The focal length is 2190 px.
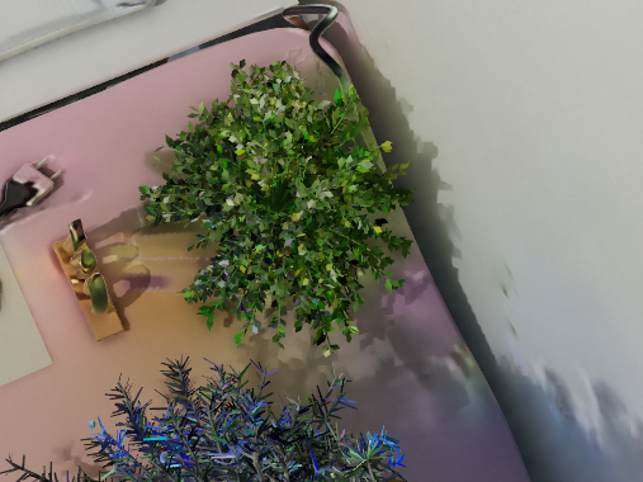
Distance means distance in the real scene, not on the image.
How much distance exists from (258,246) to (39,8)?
0.326 m

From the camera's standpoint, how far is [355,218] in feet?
6.565

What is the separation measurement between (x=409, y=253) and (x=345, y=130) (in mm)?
142

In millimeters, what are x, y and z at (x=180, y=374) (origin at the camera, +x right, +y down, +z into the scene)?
(-126, 119, 1949)

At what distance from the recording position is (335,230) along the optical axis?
1.984 meters

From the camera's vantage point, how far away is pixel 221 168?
2011mm

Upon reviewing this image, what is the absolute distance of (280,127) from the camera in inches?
79.20

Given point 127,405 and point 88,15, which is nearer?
point 127,405

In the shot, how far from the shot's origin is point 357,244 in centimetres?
201.7

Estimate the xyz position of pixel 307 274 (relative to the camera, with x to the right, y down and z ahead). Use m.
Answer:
(-0.013, 0.031, 1.987)

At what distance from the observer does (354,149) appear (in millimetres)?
2097

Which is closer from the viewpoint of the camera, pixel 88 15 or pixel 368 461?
pixel 368 461

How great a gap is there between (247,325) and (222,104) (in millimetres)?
219

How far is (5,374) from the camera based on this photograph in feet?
6.620

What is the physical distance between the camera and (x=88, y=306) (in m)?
2.036

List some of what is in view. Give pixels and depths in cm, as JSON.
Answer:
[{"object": "green artificial plant", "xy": [288, 202], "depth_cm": 204.0}, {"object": "power cord", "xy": [27, 193], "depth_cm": 204.1}, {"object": "ornament", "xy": [100, 320], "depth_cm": 203.5}]

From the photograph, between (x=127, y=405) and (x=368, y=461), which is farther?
(x=127, y=405)

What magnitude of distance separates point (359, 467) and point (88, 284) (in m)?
0.685
